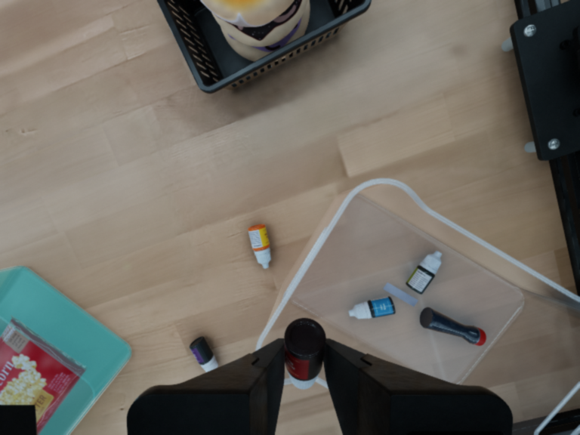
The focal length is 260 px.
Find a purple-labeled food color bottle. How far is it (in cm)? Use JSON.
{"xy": [202, 356], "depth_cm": 29.8}
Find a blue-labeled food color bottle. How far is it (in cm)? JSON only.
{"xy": [381, 308], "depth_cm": 27.5}
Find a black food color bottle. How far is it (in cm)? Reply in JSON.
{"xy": [416, 279], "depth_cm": 27.0}
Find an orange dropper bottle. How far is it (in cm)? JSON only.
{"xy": [260, 239], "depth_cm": 27.3}
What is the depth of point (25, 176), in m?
0.30
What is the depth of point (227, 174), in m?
0.28
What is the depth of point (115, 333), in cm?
32.2
